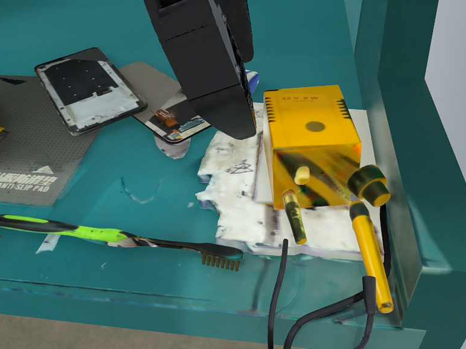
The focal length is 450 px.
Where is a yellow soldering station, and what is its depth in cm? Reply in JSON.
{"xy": [307, 174], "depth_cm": 29.5}
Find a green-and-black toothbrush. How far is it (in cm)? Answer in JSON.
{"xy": [205, 250], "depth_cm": 28.7}
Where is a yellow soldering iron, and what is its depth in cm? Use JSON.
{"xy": [366, 238], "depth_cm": 28.0}
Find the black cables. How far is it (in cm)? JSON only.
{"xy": [278, 286], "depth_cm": 26.4}
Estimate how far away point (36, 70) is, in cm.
51.0
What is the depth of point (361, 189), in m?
0.297
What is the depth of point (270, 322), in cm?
25.9
